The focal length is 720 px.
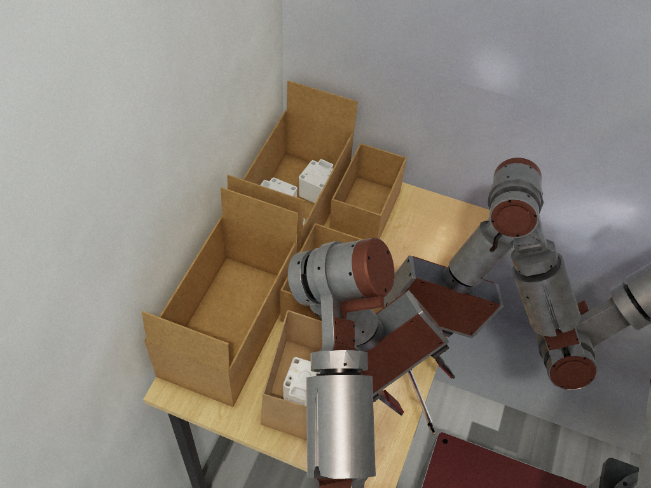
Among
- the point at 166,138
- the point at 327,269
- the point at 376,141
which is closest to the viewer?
the point at 327,269

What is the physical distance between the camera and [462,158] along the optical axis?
4.617 ft

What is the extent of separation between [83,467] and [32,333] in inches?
14.31

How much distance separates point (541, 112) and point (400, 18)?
29.3 centimetres

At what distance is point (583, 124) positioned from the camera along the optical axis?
124.1cm

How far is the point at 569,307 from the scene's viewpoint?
1028mm

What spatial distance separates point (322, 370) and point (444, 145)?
739 mm

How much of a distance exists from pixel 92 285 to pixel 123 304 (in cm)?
11.6

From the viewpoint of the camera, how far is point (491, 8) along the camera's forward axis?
1139 millimetres

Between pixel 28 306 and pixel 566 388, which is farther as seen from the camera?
pixel 566 388

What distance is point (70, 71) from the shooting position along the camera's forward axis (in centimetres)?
75.1

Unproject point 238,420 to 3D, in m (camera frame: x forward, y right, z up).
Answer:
(1.193, -0.144, -0.291)

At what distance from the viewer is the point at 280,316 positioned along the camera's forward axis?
1312 millimetres

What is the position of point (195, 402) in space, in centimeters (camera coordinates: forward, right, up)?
(120.8, -21.8, -26.5)

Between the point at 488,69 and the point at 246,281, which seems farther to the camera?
the point at 246,281

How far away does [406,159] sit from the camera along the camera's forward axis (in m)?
1.419

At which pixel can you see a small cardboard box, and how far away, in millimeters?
(358, 198), 1480 millimeters

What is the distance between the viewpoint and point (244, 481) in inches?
75.56
